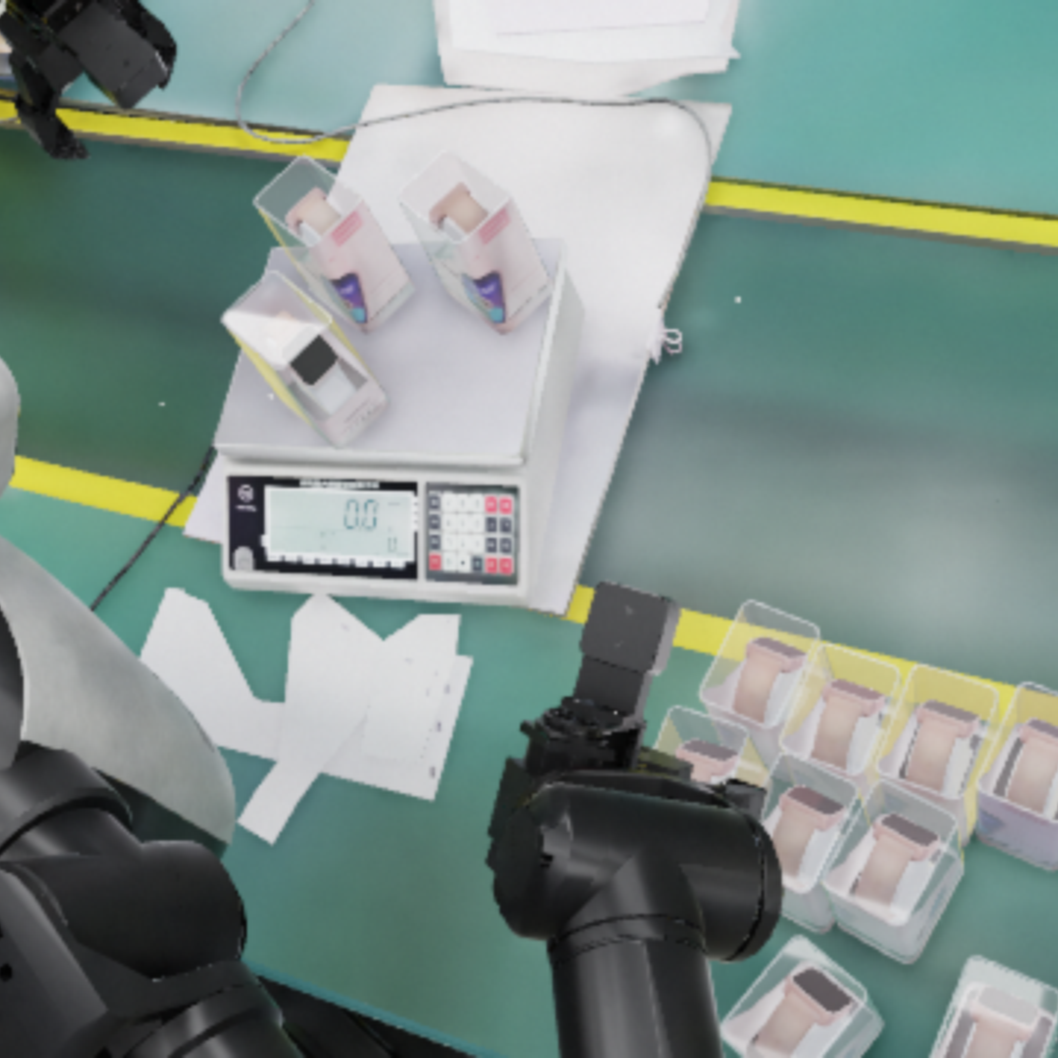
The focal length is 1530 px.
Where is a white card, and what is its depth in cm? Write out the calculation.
Position in the image: (398, 668)
Edge pixels: (396, 758), (425, 614)
Apparent span = √((425 − 396)² + (758 − 614)²) = 147 px
Real span ≈ 13.0 cm
Distance = focal length × real span / apparent span = 1530 × 13.0 / 147 = 135.3 cm
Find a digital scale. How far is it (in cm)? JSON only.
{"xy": [398, 527], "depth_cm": 133.6}
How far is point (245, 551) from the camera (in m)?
1.39
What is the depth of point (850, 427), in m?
1.34
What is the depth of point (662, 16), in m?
1.56
